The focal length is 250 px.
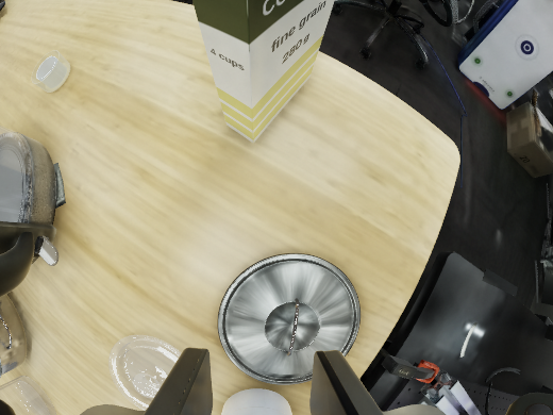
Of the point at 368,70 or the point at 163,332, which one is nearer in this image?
the point at 163,332

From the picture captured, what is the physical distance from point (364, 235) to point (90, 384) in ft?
1.068

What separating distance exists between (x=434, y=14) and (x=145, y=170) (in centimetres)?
129.6

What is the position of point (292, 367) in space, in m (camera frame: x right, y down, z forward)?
(0.017, 0.138, 0.186)

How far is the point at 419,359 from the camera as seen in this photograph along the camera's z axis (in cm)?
27.1

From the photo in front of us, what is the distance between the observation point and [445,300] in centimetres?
28.1

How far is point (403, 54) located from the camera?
1099 mm

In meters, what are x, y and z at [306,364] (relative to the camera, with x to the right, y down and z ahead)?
(0.029, 0.135, 0.187)

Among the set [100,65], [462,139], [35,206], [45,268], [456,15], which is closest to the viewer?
[35,206]

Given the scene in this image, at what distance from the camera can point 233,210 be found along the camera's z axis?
0.202 metres

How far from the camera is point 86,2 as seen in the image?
0.708 feet

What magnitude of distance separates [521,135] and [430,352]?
1623 millimetres

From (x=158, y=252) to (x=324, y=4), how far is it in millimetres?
222

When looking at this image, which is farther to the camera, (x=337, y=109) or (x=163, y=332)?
(x=337, y=109)

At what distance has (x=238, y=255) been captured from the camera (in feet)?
0.651

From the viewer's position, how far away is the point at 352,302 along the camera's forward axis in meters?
0.198

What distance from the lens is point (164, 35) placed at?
215mm
